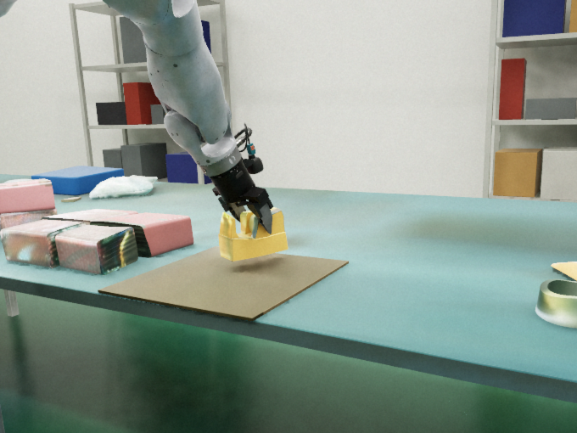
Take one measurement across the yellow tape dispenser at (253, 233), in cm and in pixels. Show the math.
Real size ≈ 13.2 cm
Opposite edges: (219, 237), (284, 231)
Apparent size = √((284 - 219)² + (237 - 231)²) = 65 px
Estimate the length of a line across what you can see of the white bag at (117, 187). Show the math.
Real size ≈ 21.8 cm
Opposite edges: (92, 190), (153, 183)
Apparent size = √((153 - 92)² + (190 - 183)²) = 61 px
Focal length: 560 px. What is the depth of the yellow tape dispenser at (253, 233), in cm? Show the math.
Distance from the camera = focal length × real size / apparent size = 560 × 13.2 / 65 = 113.7 cm
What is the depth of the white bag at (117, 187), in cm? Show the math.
Distance from the camera = focal length × real size / apparent size = 560 × 21.8 / 61 = 200.1 cm
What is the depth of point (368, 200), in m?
1.873
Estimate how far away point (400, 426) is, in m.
1.877
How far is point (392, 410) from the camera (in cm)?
197.8
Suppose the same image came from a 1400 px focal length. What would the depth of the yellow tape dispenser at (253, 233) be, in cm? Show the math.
Distance from the camera = focal length × real size / apparent size = 1400 × 13.2 / 65 = 284.3 cm
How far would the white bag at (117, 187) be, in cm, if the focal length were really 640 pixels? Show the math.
Distance from the camera = focal length × real size / apparent size = 640 × 21.8 / 61 = 228.7 cm
